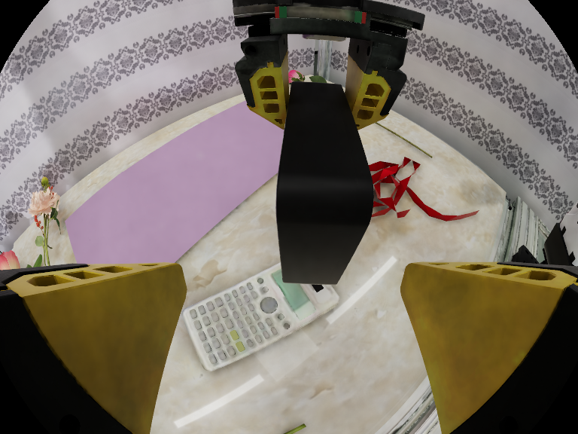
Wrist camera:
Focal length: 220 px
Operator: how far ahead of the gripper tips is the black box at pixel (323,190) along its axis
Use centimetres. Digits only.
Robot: 2.1
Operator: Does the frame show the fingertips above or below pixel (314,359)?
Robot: above
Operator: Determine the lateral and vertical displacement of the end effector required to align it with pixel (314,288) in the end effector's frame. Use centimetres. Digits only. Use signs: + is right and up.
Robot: 2.6, -10.1
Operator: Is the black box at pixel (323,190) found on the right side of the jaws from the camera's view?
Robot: yep
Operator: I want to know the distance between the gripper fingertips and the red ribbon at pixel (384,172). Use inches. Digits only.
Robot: 13.2
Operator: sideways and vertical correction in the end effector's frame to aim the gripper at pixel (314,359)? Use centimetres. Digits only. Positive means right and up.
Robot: 2.5, -16.0
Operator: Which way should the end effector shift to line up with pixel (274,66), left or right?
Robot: left
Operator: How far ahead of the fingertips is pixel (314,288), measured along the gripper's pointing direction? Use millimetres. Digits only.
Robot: 140
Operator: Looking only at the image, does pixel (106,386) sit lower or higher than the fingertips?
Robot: lower
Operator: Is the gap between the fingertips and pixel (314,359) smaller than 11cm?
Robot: nope
